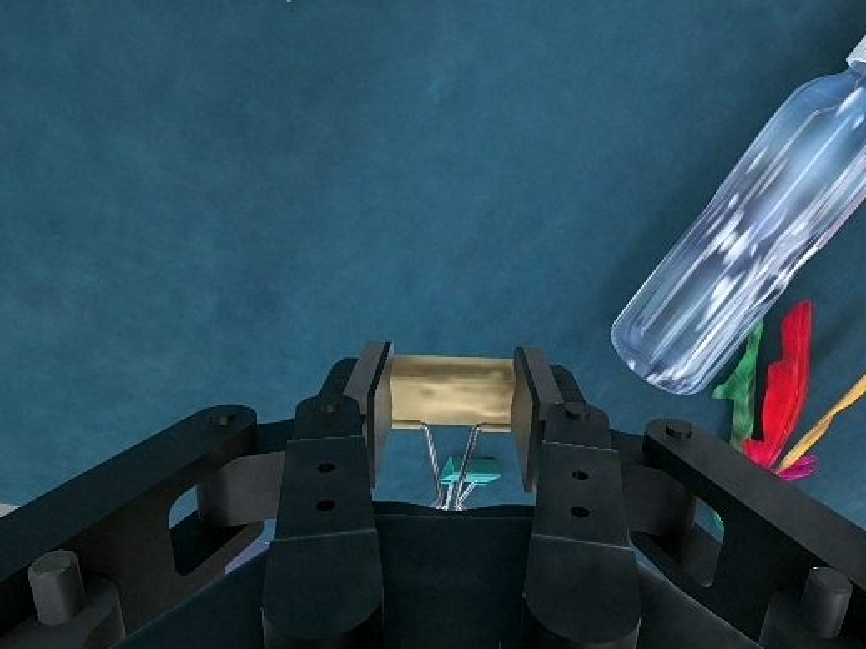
- finger alignment to the colourful feather shuttlecock at <780, 406>: 20.9 centimeters to the right, 10.7 centimeters down.
- sideways offset of the clear bottle at <803, 171> from fingertips: 14.7 centimeters to the right.
- Camera frame vertical offset sign from the gripper axis for the clear bottle at <803, 171>: Up.
- tool tip to the clear bottle at <803, 171> along axis: 11.2 centimeters.
- depth to the colourful feather shuttlecock at <780, 406>: 38.7 centimeters.
